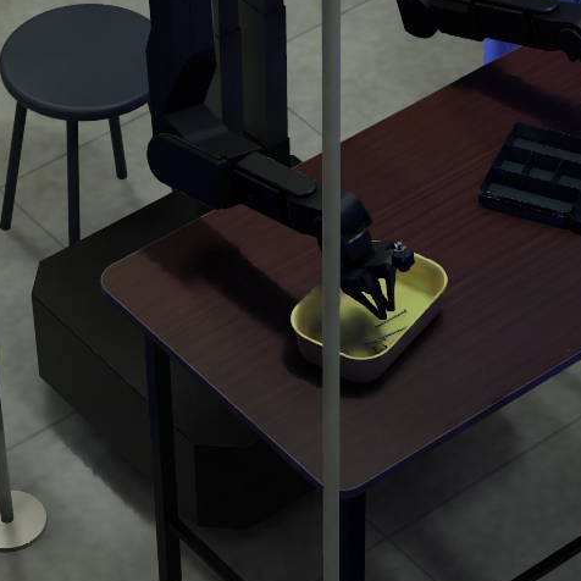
Work out how far pixel (488, 223) is from the camera's viewpoint.

4.68 m.

Which is the far one, pixel (83, 358) or pixel (363, 397)?

Pixel (83, 358).

Find the distance between the black parts bin at (547, 171) and the camera.

4.77 m.

Can you tell me which is farther away, pixel (402, 51) or pixel (559, 42)?

Pixel (402, 51).

camera to pixel (1, 570) distance pls

5.14 m.

